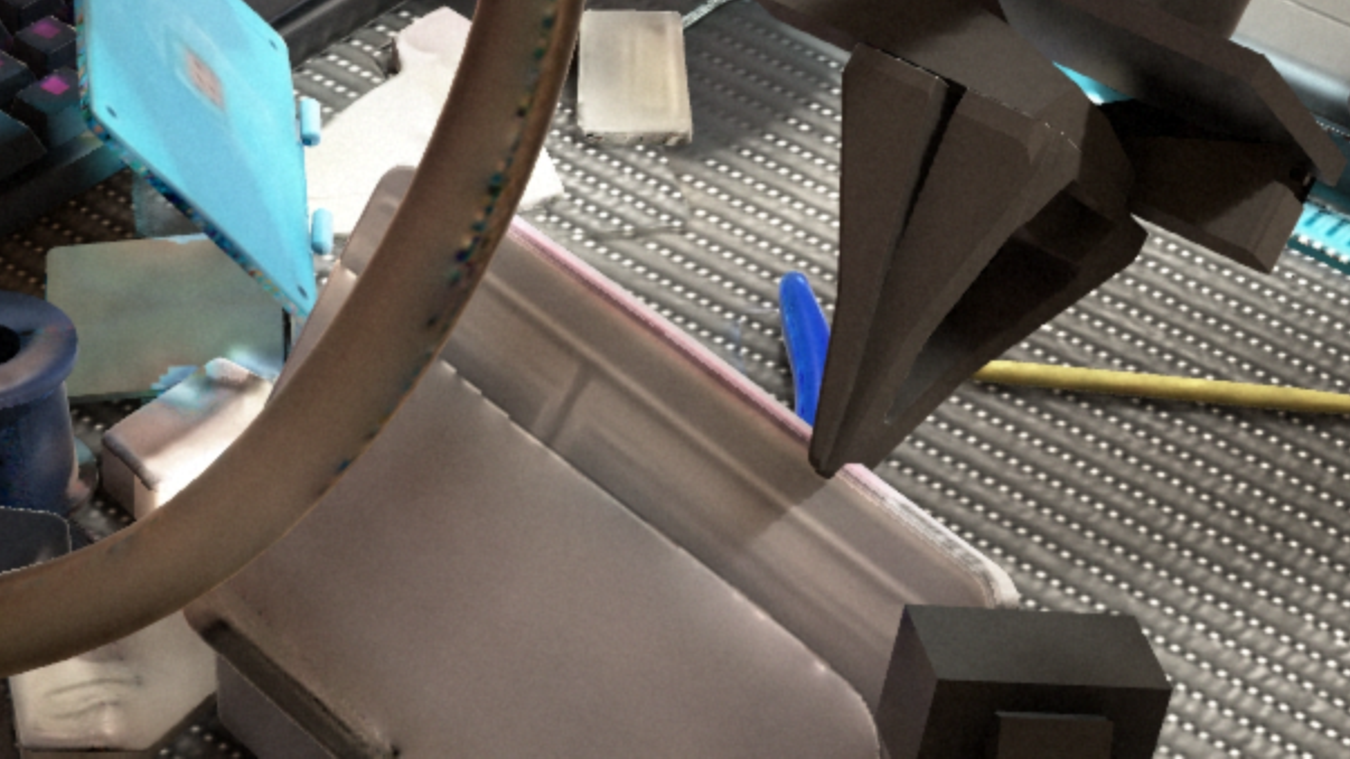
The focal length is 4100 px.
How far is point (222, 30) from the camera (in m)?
1.00
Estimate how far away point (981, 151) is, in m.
0.75
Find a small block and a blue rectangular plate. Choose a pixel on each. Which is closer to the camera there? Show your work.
Small block: at (650, 57), depth: about 109.1 cm
Blue rectangular plate: at (164, 50), depth: about 96.0 cm
Comparison: 96.0 < 109.1
Closer to the camera: blue rectangular plate
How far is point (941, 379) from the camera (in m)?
0.78
